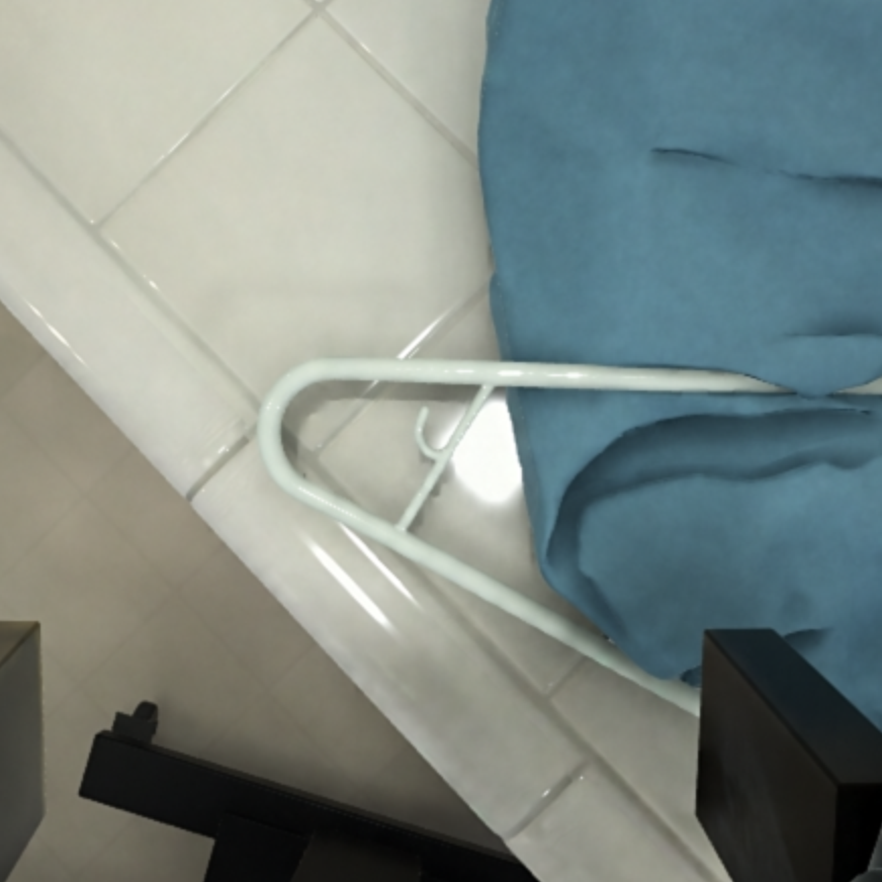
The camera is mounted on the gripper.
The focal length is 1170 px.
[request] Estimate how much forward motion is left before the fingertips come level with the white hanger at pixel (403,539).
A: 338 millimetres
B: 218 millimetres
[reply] B: 218 millimetres
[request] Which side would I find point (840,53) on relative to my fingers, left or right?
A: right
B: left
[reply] A: right
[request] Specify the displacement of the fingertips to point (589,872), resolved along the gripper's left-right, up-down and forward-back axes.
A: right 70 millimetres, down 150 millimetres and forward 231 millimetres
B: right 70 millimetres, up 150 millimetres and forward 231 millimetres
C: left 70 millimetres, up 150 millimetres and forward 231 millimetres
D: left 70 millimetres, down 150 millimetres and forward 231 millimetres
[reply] A: right 70 millimetres, down 150 millimetres and forward 231 millimetres
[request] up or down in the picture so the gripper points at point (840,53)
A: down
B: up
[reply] B: up
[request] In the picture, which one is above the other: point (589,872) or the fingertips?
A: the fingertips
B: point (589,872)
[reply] A: the fingertips
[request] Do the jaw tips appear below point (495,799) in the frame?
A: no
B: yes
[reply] A: no
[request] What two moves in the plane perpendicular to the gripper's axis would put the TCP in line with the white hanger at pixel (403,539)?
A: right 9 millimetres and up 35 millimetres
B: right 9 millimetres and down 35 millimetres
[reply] B: right 9 millimetres and down 35 millimetres
